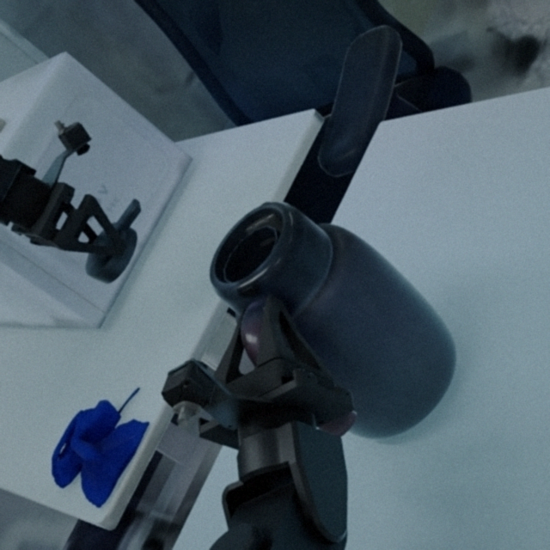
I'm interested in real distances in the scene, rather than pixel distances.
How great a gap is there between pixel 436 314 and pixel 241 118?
1.137 metres

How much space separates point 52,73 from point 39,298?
1.016 ft

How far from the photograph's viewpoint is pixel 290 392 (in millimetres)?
691

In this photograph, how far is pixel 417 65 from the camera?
166.1cm

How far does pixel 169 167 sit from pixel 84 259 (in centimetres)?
19.7

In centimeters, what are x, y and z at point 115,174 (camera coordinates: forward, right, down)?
(140.7, -22.5, -14.3)

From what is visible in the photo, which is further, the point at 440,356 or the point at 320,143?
the point at 320,143

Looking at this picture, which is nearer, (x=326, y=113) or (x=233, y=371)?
(x=233, y=371)

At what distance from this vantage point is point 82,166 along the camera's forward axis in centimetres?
137.6

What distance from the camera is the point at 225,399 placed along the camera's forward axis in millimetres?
682

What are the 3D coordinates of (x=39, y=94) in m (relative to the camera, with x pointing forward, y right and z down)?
(1.348, -0.318, -0.245)

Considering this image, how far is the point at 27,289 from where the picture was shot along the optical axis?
136.2 cm

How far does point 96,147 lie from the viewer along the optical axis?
139.1cm

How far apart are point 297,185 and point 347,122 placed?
0.403 metres

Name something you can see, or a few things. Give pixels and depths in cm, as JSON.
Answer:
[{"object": "blue cloth", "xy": [91, 427], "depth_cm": 120.4}]

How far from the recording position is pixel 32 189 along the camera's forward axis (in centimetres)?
107.8

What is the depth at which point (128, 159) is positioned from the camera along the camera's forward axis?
142.0 centimetres

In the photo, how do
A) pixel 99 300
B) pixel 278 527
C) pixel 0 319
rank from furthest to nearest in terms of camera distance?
pixel 0 319 → pixel 99 300 → pixel 278 527
